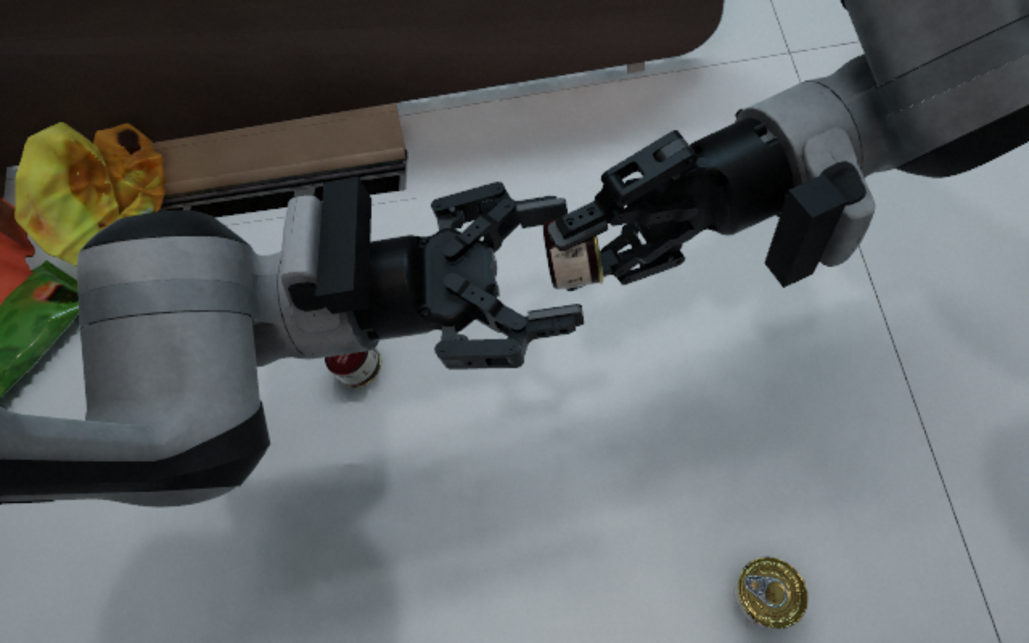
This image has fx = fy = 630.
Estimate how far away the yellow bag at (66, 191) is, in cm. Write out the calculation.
Real span ≈ 19.5 cm
Endpoints: (19, 224), (147, 137)
Span in pixels = √((147 - 19)² + (224 - 137)²) = 155 px
Depth = focal length · real span / span in pixels = 630 · 19.5 / 155 = 79.3 cm
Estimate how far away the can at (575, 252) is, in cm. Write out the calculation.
Real span ≈ 3.7 cm
Endpoints: (546, 256), (599, 249)
Span in pixels = √((599 - 546)² + (256 - 249)²) = 53 px
Depth = focal length · real span / span in pixels = 630 · 3.7 / 53 = 44.0 cm
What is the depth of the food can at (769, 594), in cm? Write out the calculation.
Real span ≈ 5.6 cm
Endpoints: (746, 618), (795, 569)
Span in pixels = √((795 - 746)² + (618 - 569)²) = 69 px
Depth = focal length · real span / span in pixels = 630 · 5.6 / 69 = 51.1 cm
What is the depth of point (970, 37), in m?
0.346
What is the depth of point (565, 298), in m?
0.699
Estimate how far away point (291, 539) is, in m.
0.630
